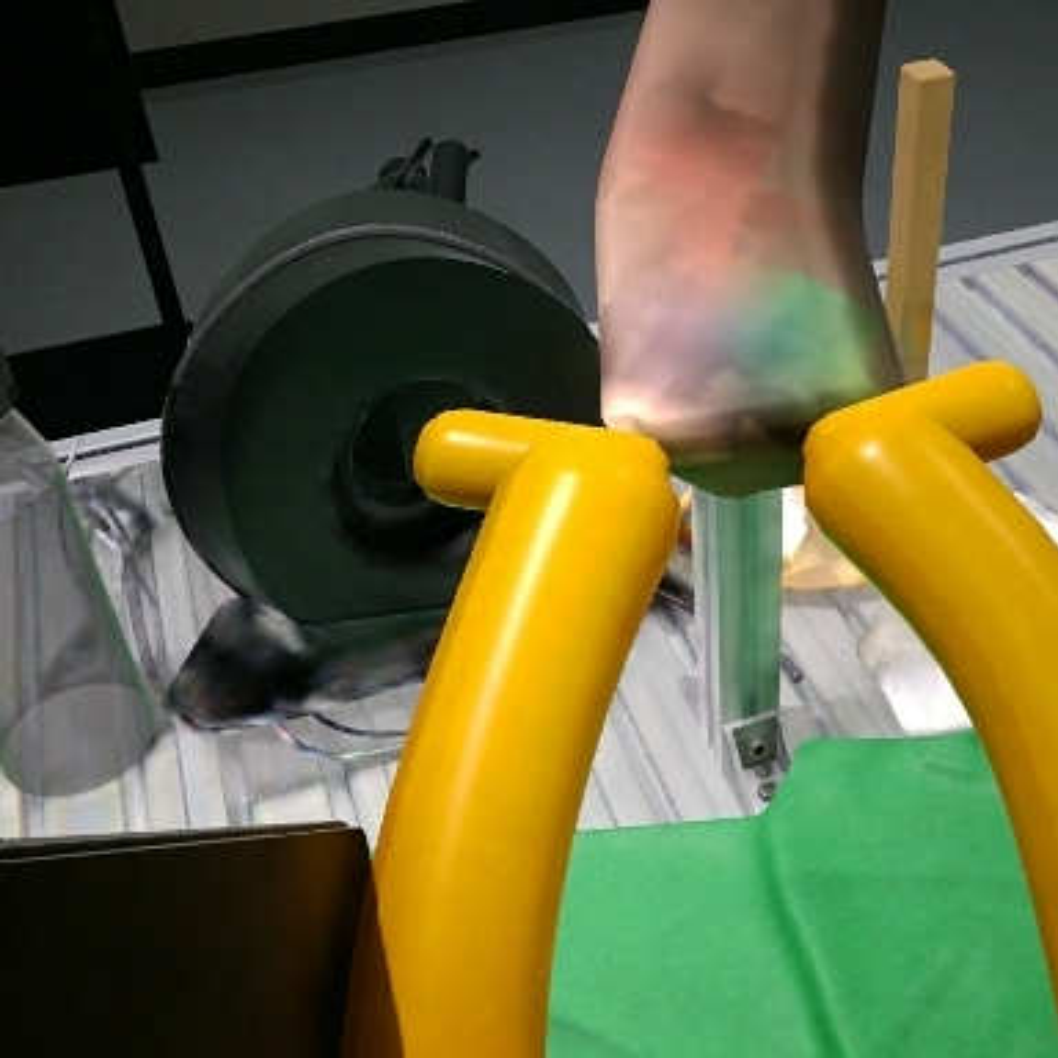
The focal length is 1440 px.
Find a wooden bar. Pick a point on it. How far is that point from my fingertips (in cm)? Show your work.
Where the fingertips would meet: pixel (775, 874), depth ≈ 11.0 cm
Wooden bar: pixel (905, 309), depth ≈ 67.1 cm
Forward = object depth − fingertip depth = 67.1 − 11.0 = 56.1 cm
Right of the fingertips ≈ 8.8 cm
Down from the fingertips ≈ -12.8 cm
Straight-line distance = √(forward² + right² + down²) = √(56.1² + 8.8² + (-12.8)²) = 58.2 cm
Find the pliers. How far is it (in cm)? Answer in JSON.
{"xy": [709, 345], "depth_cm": 12.7}
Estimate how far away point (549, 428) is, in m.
0.121
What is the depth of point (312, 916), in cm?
9.2
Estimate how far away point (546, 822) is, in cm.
10.5
